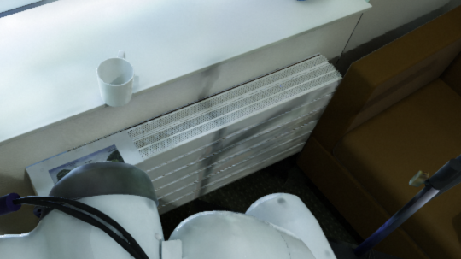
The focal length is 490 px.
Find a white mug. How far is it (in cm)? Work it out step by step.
Location: (113, 69)
Endpoints: (112, 57), (122, 105)
Size in pixels = √((122 - 112)² + (105 - 57)²) = 49 px
Actual size ≈ 12.2 cm
Depth = focal length · actual size / size in pixels = 490 · 12.2 / 49 = 122.0 cm
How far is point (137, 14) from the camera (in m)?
1.439
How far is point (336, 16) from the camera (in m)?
1.501
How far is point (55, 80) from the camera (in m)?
1.284
